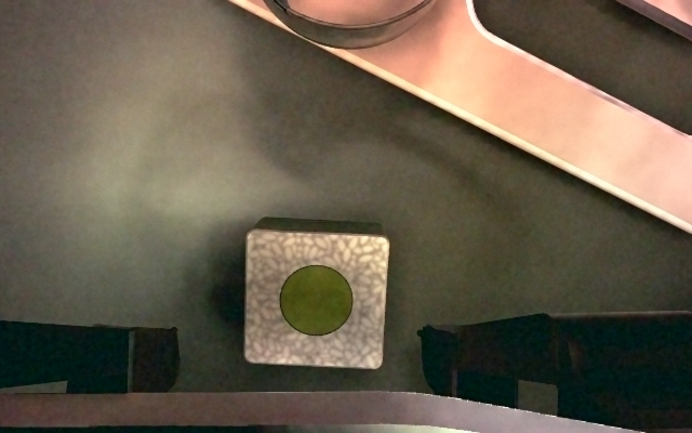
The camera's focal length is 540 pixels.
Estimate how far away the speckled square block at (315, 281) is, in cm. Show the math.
Physical size ≈ 3.9 cm
Edges: (311, 365), (318, 219)
Size in pixels = √((318 − 311)² + (365 − 219)²) = 146 px
Depth = focal length × physical size / size in pixels = 540 × 3.9 / 146 = 14.4 cm
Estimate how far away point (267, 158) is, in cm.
15.6
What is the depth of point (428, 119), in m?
0.154
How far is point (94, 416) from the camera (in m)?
0.025
